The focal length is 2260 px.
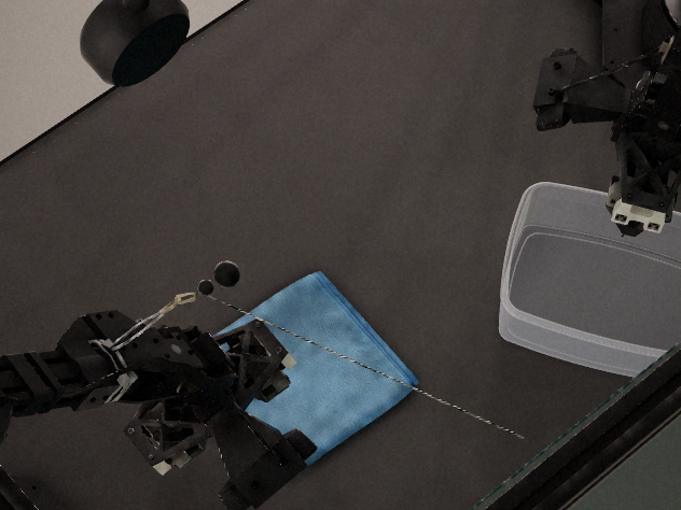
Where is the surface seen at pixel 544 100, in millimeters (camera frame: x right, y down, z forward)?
(179, -135, 1976)

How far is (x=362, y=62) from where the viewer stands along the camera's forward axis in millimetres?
2250

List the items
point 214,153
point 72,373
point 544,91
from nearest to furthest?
1. point 72,373
2. point 544,91
3. point 214,153

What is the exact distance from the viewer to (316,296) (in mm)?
2114

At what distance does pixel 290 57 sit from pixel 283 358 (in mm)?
434

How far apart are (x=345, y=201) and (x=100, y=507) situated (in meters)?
0.390

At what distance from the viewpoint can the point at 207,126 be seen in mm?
2197

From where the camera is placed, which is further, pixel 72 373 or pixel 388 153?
pixel 388 153

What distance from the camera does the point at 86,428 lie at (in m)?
2.036

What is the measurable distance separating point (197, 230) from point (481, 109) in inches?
12.44

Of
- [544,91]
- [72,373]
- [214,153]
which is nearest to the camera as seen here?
[72,373]

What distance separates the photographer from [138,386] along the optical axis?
1757mm

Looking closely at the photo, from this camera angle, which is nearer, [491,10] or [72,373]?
[72,373]

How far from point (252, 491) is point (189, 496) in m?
0.193

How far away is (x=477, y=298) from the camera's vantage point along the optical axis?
2.139m

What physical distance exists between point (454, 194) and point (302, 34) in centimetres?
23.0

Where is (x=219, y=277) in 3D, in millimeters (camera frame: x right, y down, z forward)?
(-93, 17, 1736)

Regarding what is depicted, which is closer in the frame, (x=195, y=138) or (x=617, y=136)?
(x=617, y=136)

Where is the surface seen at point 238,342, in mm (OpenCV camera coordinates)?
(-88, 76, 1942)

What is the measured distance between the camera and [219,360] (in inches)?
72.23

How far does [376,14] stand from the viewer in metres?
2.279

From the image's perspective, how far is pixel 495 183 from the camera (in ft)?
7.219

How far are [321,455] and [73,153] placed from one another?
0.389 metres
